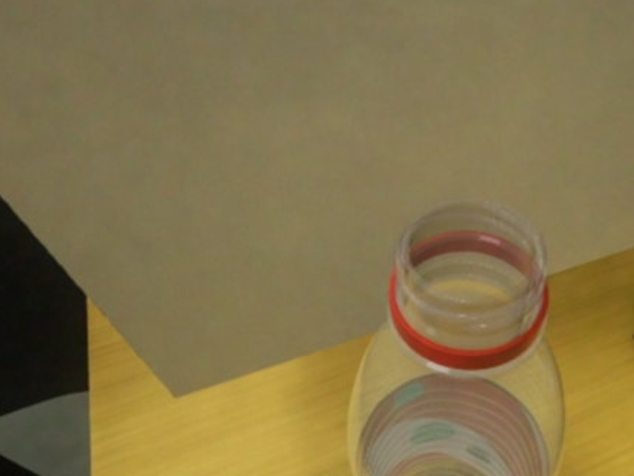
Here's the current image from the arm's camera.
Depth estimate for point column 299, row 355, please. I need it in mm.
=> Its depth is about 182 millimeters.
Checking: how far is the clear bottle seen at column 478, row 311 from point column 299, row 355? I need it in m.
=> It comes to 0.116 meters.
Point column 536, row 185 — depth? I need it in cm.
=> About 15.2 centimeters from the camera.
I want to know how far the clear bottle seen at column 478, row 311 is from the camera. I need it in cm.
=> I'd estimate 7.5 centimeters.
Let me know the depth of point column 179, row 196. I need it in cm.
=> The camera is 12.9 centimeters from point column 179, row 196.
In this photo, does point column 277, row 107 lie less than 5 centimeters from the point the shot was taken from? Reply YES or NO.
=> NO
